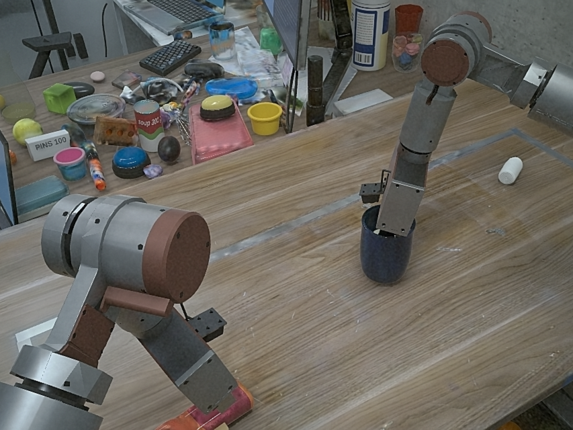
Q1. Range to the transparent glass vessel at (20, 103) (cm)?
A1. 150

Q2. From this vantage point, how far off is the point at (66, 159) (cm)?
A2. 131

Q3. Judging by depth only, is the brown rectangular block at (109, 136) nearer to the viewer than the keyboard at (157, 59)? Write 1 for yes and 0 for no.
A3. 1

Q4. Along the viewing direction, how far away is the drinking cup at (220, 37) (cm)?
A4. 174

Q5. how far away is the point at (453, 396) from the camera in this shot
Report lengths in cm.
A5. 79

